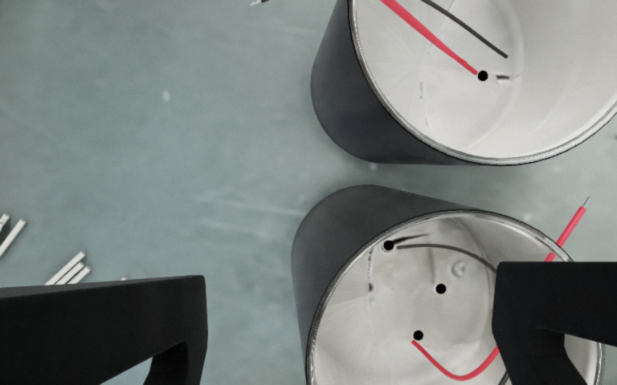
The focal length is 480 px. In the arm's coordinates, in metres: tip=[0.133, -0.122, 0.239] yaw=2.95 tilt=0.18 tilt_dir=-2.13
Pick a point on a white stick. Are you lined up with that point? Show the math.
White stick: at (4, 244)
Going straight down, the gripper lands at: (298, 204)
Offset right in the picture ≈ -0.175 m
Offset up in the picture ≈ -0.023 m
Picture right, in the arm's axes = (cos(yaw), sin(yaw)) = (cos(2.95), sin(2.95)) = (-0.982, 0.190)
Picture up, in the arm's axes = (-sin(yaw), cos(yaw)) = (-0.190, -0.982)
Move = offset right × picture right + offset up × picture up = -0.175 × (-0.982, 0.190) + (-0.023) × (-0.190, -0.982) = (0.176, -0.011) m
Goal = tip + move = (0.133, -0.122) + (0.176, -0.011) = (0.309, -0.133) m
Length of the move = √(0.176² + (-0.011)²) = 0.176 m
Lined up (within 0.02 m)? 0.176 ≥ 0.02, so no
